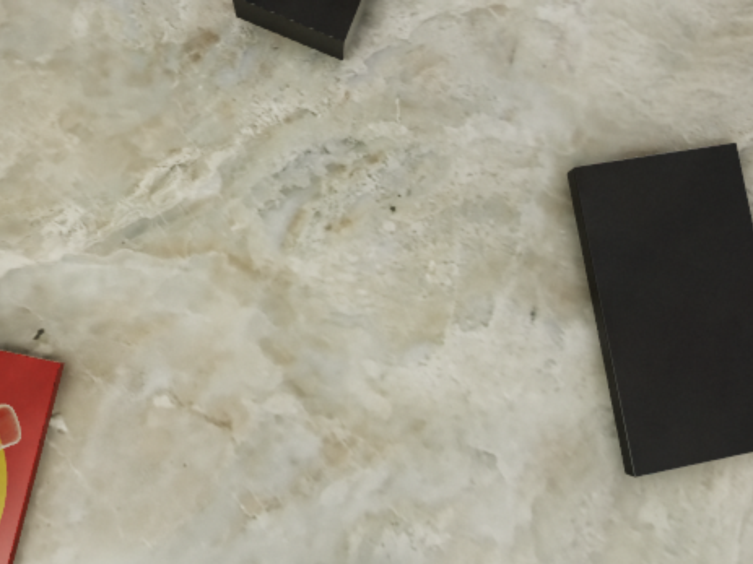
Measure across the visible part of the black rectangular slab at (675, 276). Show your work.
Actual size ≈ 14.0 cm
Opposite edges: (651, 154), (712, 461)
Size in pixels = √((712 − 651)² + (461 − 154)²) = 313 px
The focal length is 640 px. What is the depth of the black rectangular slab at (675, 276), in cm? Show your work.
Depth = focal length × actual size / size in pixels = 640 × 14.0 / 313 = 28.6 cm
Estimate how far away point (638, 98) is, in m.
0.30
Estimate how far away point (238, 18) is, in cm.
28.2
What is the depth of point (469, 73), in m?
0.29
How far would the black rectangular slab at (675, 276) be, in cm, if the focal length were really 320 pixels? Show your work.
Depth = focal length × actual size / size in pixels = 320 × 14.0 / 313 = 14.3 cm
